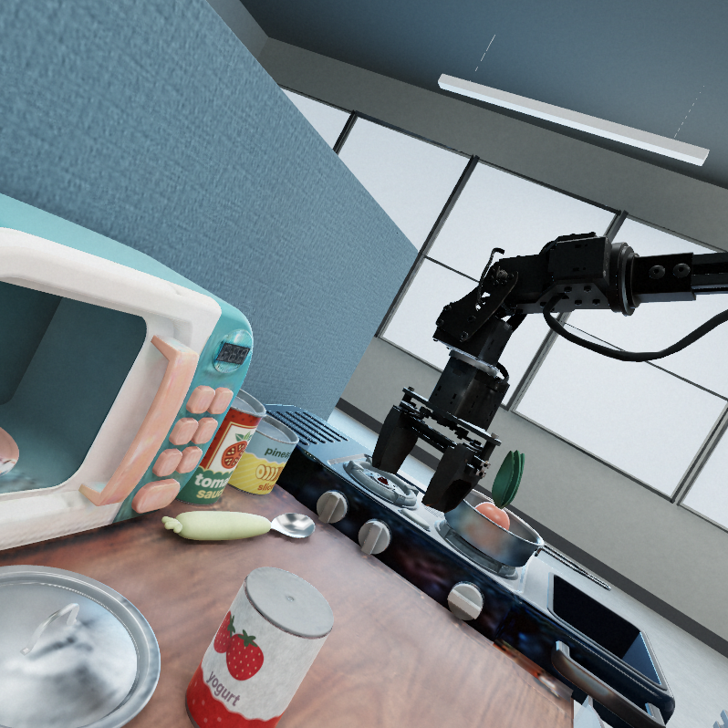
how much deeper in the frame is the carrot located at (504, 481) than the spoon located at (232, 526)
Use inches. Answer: 4.9
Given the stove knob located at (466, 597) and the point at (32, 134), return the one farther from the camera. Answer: stove knob located at (466, 597)
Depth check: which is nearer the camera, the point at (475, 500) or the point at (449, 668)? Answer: point at (449, 668)
